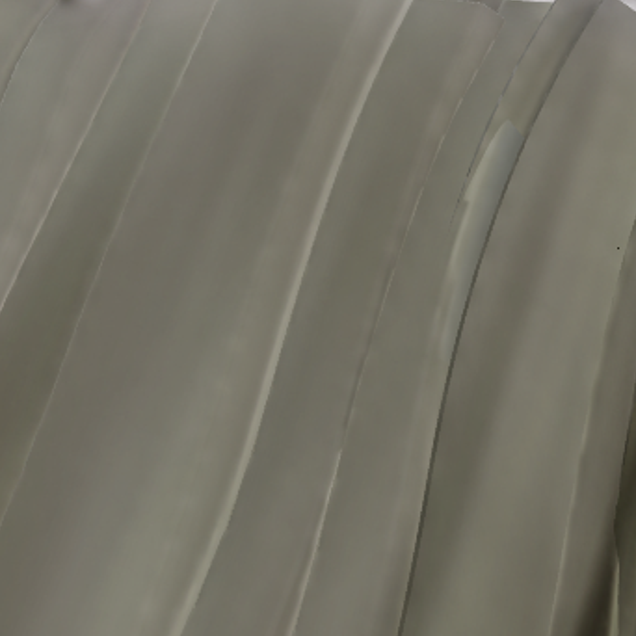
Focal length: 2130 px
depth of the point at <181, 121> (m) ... 0.362
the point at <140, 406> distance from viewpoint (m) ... 0.306
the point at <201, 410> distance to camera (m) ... 0.304
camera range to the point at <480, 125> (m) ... 0.364
